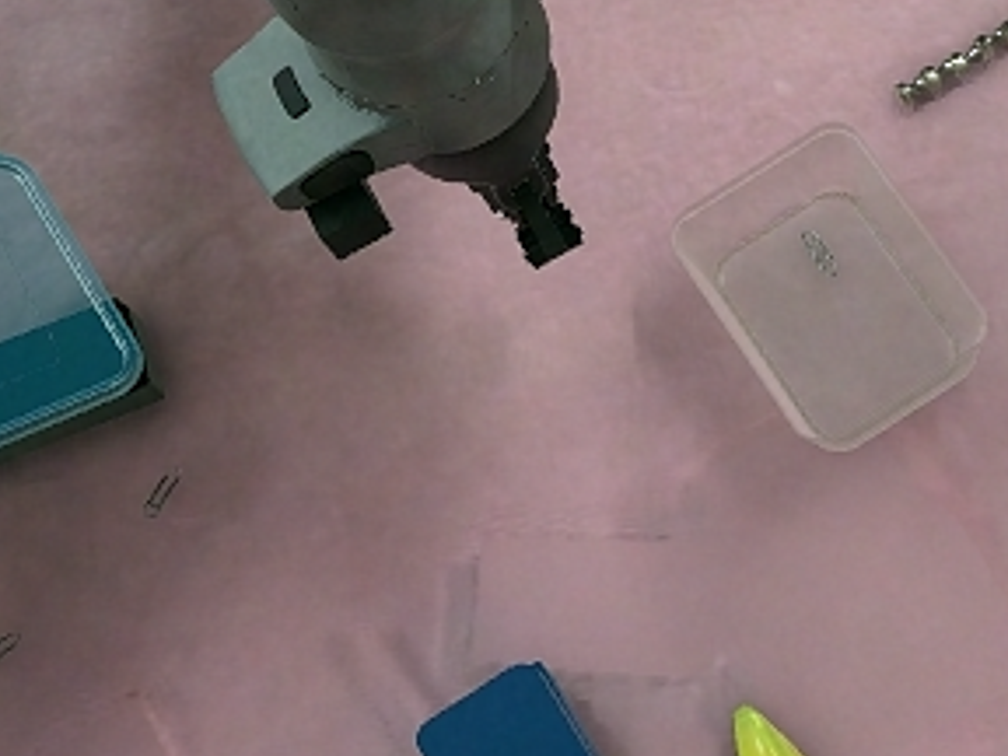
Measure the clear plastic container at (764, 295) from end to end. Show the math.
Actual span: about 14.4 cm
Endpoints: (752, 167), (916, 409)
Span in pixels = sqrt((916 - 752)^2 + (409 - 167)^2) = 292 px
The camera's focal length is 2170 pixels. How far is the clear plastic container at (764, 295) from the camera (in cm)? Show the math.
Depth = focal length * actual span / span in pixels = 2170 * 14.4 / 292 = 107.0 cm
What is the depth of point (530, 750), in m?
0.981
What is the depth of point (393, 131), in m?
0.822
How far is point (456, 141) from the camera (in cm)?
84.3
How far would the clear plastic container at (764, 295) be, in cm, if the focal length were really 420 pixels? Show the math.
Depth = focal length * actual span / span in pixels = 420 * 14.4 / 292 = 20.7 cm
